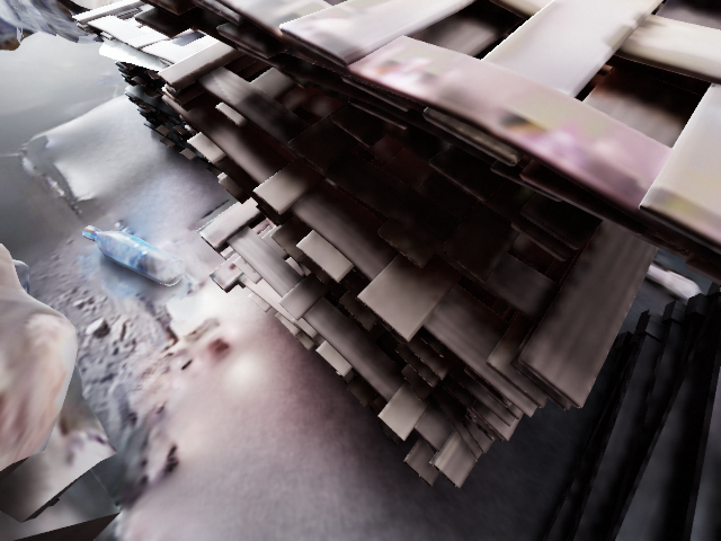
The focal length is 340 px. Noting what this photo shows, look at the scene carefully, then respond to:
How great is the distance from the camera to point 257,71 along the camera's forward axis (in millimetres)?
281

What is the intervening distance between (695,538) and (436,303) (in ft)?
0.818

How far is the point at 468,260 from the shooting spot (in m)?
0.172

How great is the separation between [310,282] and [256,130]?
0.460 feet

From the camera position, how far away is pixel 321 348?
11.56 inches

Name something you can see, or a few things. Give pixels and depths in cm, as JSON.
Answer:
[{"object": "blue clear bottle", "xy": [156, 257], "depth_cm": 47.9}]

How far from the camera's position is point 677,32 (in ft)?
0.413

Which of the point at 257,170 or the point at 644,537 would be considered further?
the point at 644,537

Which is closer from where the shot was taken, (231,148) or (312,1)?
(312,1)

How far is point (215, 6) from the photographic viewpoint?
13.6 centimetres

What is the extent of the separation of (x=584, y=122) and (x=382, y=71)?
62 mm

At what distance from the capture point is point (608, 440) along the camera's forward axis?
1.163 ft

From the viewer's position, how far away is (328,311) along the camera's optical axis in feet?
1.013

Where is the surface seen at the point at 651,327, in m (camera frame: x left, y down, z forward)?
(-0.357, 0.070, 0.411)

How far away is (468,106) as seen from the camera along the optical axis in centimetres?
9.7

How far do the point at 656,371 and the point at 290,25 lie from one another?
47.6cm

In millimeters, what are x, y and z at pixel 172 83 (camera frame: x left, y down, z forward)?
(130, -130, 234)
